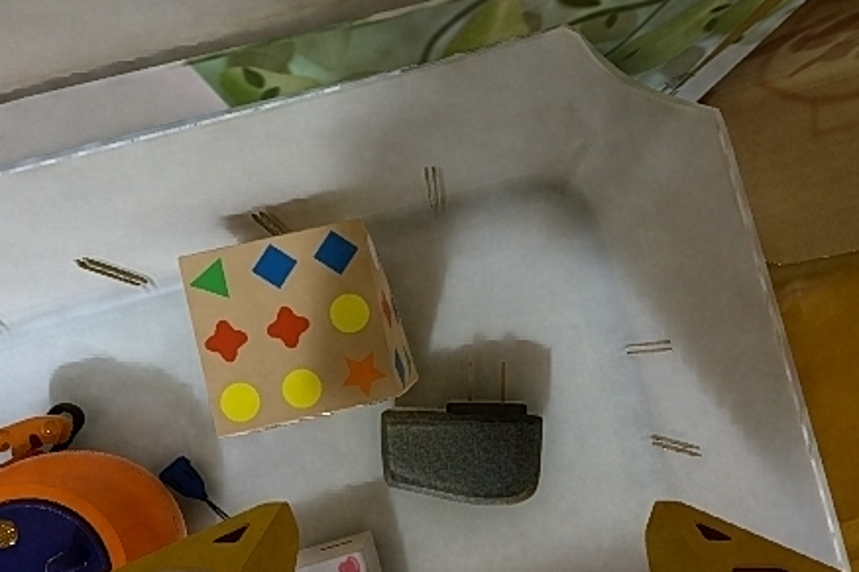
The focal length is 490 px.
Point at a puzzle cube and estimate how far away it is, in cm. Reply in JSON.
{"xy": [258, 319], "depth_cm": 14.7}
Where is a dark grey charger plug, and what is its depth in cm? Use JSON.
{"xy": [508, 472], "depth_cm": 17.7}
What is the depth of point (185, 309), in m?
0.202
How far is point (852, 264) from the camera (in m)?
0.213
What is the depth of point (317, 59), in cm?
10.5
